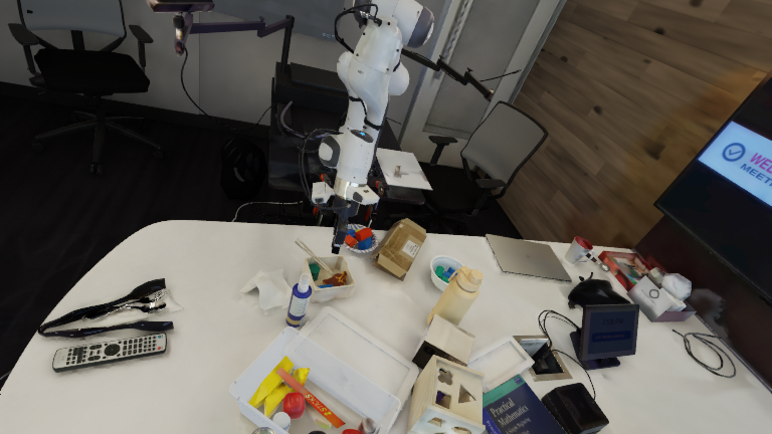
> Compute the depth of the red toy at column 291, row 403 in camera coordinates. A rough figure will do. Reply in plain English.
The red toy at column 291, row 403 sits 0.8 meters from the camera.
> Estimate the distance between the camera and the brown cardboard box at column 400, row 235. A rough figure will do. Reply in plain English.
The distance from the camera to the brown cardboard box at column 400, row 235 is 1.4 meters.
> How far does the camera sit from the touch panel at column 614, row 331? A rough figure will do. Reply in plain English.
The distance between the lens and the touch panel at column 614, row 331 is 1.2 meters.
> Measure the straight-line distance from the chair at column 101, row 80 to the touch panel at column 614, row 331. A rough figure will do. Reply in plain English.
The 3D distance between the chair at column 101, row 80 and the touch panel at column 614, row 331 comes to 2.8 meters.
